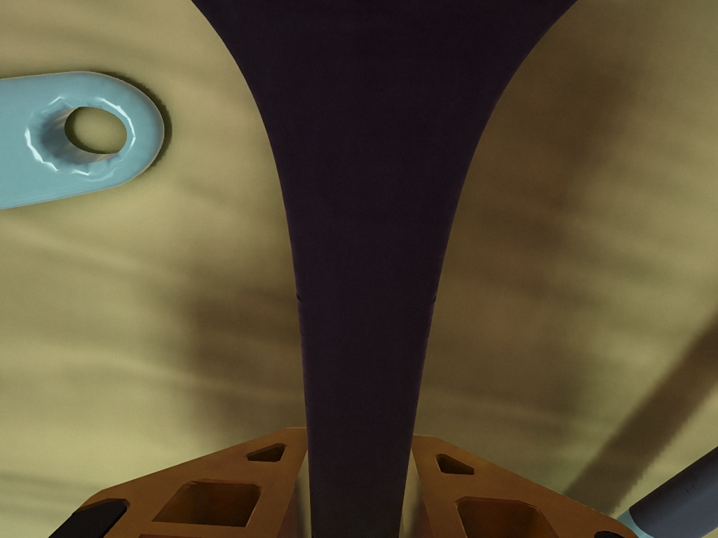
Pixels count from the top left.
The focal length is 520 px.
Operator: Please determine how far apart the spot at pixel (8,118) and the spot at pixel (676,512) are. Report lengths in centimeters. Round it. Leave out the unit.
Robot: 15
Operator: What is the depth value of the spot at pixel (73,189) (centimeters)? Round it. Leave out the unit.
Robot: 10
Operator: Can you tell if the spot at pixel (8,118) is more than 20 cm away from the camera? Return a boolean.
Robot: false
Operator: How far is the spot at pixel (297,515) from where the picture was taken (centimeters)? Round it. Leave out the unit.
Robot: 8
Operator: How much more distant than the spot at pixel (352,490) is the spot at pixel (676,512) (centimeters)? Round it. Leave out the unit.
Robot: 4
